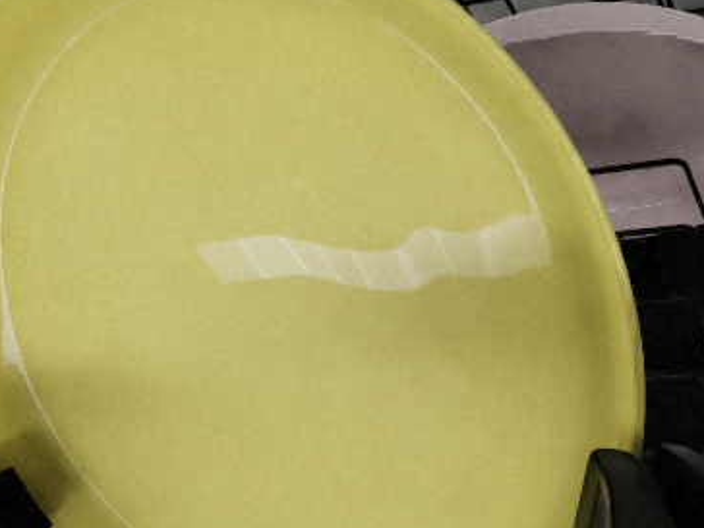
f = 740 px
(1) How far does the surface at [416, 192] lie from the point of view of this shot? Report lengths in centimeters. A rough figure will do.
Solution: roughly 13cm
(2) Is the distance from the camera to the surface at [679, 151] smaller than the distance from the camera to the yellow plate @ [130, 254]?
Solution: nope
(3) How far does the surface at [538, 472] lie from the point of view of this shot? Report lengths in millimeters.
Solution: roughly 137mm
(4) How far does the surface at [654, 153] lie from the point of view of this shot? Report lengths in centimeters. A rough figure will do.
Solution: roughly 32cm
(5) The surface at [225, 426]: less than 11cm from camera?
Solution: nope
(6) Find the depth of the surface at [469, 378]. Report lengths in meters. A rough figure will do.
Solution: roughly 0.14m
